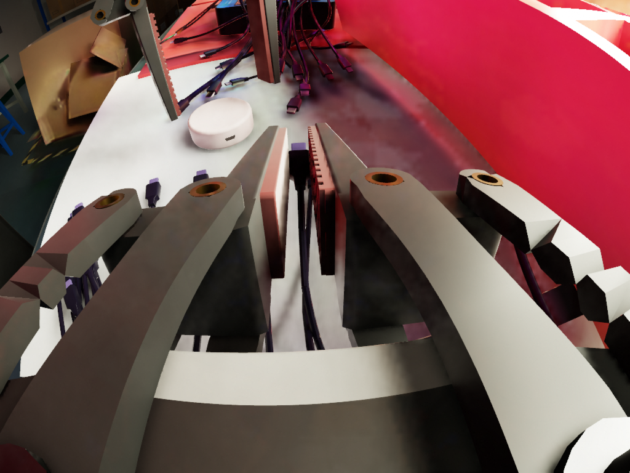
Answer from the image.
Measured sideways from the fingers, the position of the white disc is 5.0 centimetres left.
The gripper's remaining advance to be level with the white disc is 8.0 centimetres.
